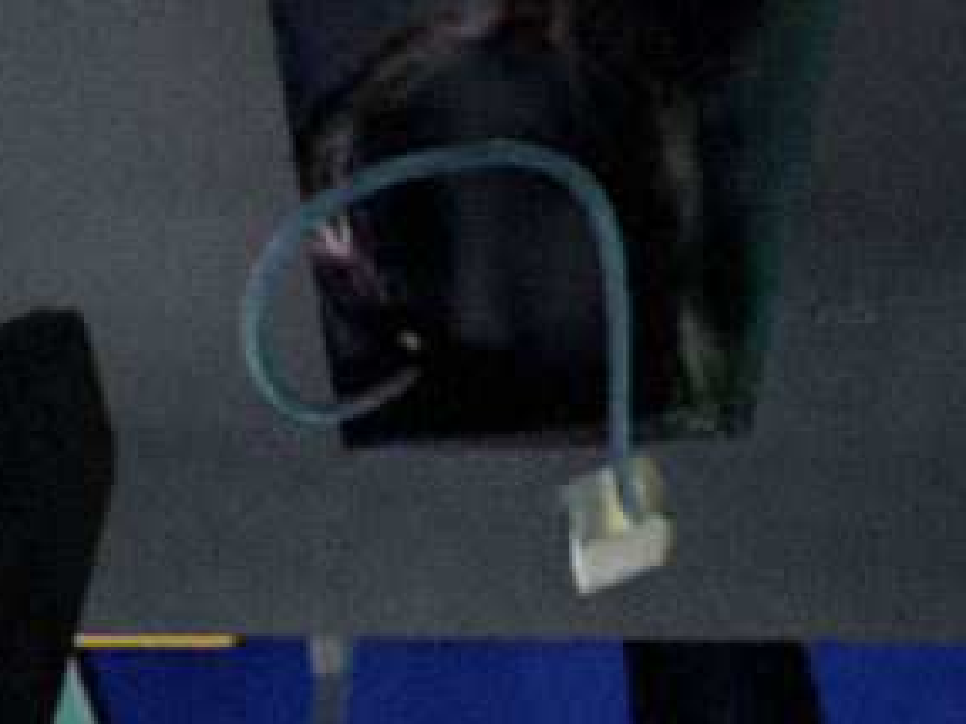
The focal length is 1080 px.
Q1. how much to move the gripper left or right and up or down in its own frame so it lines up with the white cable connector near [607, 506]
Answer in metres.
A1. 0.004 metres to the right; 0.044 metres down

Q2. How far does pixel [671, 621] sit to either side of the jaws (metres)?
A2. 0.033 metres to the right

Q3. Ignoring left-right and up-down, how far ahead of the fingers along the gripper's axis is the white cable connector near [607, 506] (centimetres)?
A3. 3.3 centimetres

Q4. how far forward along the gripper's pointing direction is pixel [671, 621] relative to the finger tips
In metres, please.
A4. 0.123 metres

